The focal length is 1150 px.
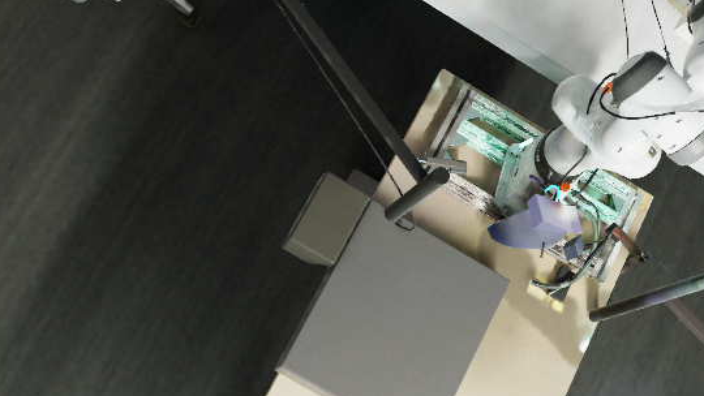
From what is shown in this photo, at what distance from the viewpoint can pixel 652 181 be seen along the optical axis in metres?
3.82

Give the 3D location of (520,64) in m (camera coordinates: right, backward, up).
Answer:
(0.558, -3.800, 0.442)

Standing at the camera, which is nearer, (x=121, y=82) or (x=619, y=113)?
(x=619, y=113)

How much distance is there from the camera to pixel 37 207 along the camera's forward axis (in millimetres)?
3340

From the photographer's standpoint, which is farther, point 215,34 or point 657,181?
point 657,181

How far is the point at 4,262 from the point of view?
3286 millimetres

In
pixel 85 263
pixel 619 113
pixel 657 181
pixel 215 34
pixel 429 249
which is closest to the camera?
pixel 619 113

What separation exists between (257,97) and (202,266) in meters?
0.56

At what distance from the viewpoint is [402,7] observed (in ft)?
12.29

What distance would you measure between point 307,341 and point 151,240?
114.0 centimetres

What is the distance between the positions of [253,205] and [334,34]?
620mm

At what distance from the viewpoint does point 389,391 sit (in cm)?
240.0

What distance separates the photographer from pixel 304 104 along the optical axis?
3.60m

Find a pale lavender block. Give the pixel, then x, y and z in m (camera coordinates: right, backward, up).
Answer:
(542, 209), at (0.400, -2.400, -0.023)

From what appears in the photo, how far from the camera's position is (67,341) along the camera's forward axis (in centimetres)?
327.8

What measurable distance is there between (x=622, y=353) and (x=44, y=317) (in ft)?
5.87

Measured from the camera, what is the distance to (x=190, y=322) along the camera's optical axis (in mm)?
3369

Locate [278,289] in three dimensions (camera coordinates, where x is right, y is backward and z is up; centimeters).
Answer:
(-22.1, -345.0, -27.6)
